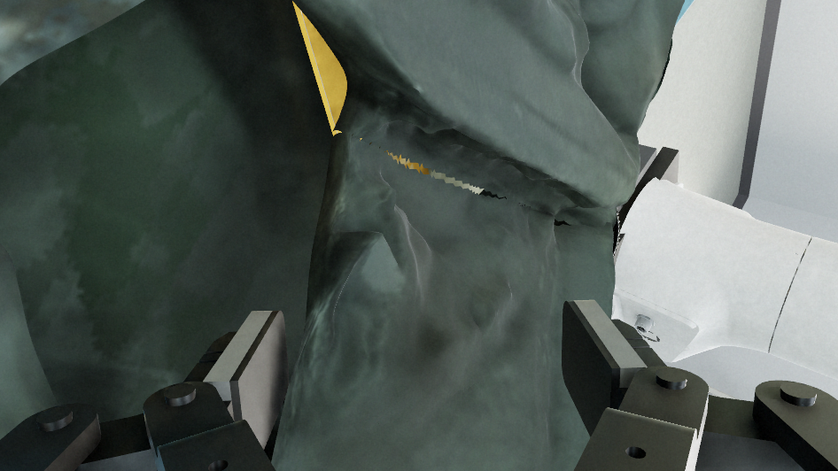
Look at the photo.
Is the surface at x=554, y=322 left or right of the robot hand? right
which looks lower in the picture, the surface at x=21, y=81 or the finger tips The finger tips are lower in the picture.
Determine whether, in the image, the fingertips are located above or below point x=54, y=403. The fingertips appear above point x=54, y=403 in the image.
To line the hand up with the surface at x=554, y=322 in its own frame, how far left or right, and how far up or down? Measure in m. Move the gripper 0.060 m to the right and 0.046 m down.
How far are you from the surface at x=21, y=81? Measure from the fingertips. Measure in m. Looks like 0.125 m.
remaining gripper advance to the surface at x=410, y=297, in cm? Close to 1.2 cm.
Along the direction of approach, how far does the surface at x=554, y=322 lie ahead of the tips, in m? Close to 0.115 m.
